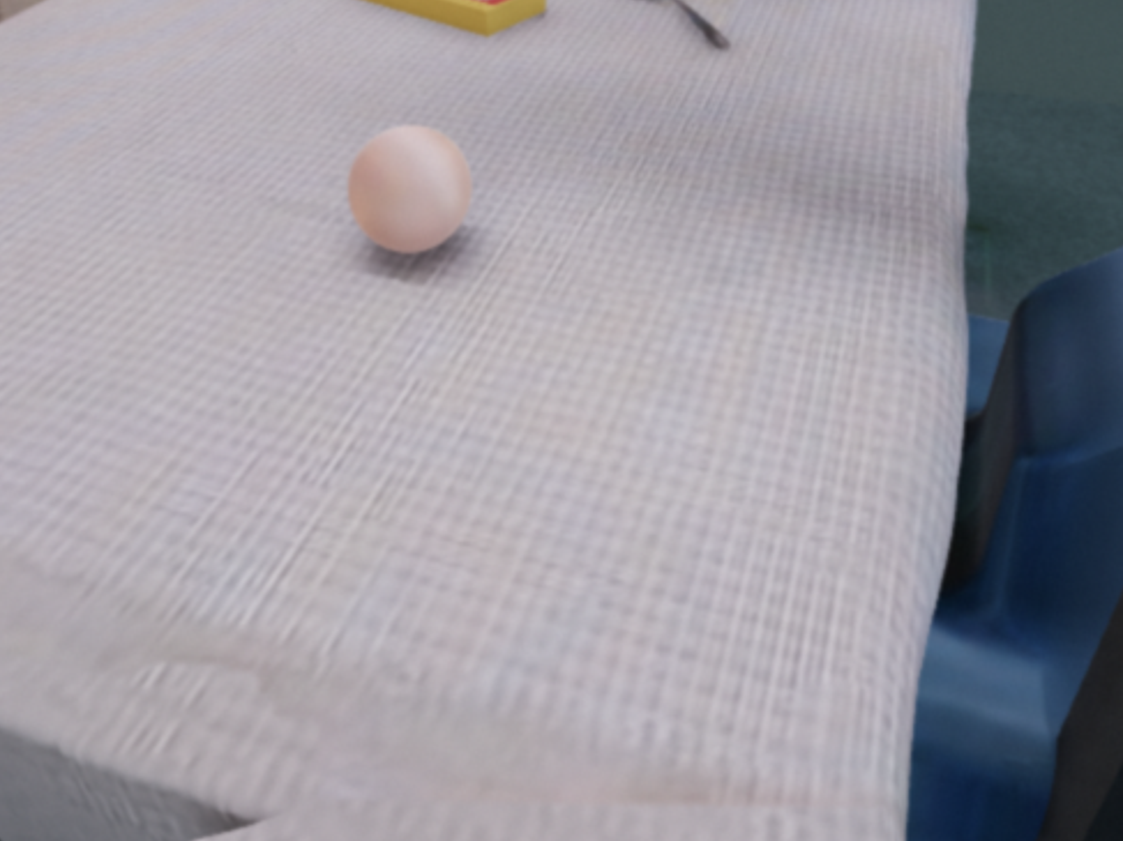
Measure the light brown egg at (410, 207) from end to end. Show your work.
Physical size ≈ 6.2 cm
Edge pixels: (410, 126), (410, 253)
Size in the image = 253 − 126 = 127 px
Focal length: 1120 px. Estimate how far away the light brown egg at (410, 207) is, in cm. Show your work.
Distance = focal length × physical size / size in the image = 1120 × 6.2 / 127 = 54.7 cm
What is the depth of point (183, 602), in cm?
39.1
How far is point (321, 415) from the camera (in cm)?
47.3
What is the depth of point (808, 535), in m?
0.407
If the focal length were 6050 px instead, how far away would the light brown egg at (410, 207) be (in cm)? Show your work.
Distance = focal length × physical size / size in the image = 6050 × 6.2 / 127 = 295.4 cm
